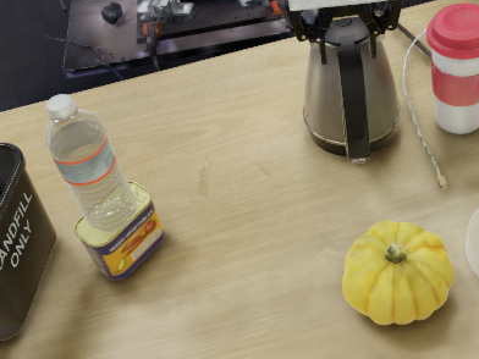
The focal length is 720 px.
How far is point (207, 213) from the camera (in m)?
0.983
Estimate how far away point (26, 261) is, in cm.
87.9
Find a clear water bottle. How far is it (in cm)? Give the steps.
Location: (99, 180)
Edge pixels: (65, 181), (118, 158)
Span in the image = sqrt((118 - 65)^2 + (181 - 158)^2) = 58 px
Real span: about 6.2 cm
Distance from the camera = focal length * real span / span in the image = 720 * 6.2 / 58 = 77.0 cm
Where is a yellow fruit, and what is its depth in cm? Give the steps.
Location: (389, 288)
Edge pixels: (344, 272), (454, 272)
Span in the image = 454 - 344 = 110 px
Real span: about 12.6 cm
Distance from the camera = focal length * real span / span in the image = 720 * 12.6 / 110 = 82.5 cm
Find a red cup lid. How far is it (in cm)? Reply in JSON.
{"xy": [451, 34], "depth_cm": 91.6}
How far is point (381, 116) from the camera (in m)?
0.989
